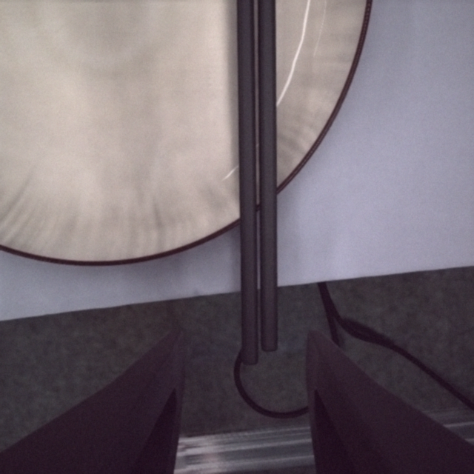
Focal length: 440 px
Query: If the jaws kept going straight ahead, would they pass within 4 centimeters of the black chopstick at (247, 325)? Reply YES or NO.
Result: YES
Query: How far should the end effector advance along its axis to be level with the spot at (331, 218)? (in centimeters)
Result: 7.7
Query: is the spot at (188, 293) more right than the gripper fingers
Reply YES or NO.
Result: NO
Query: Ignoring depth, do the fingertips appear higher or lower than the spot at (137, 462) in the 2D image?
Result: higher
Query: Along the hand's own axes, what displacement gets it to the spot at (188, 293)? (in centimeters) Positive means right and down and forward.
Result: [-2.4, 2.9, 6.9]
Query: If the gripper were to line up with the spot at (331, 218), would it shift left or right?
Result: right
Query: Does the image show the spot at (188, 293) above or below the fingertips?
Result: above
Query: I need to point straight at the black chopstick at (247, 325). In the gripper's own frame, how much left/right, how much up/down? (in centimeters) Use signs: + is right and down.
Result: [0.1, 2.0]
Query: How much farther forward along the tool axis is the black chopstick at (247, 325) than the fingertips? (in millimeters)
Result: 35
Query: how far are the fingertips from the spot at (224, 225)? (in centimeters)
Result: 5.0
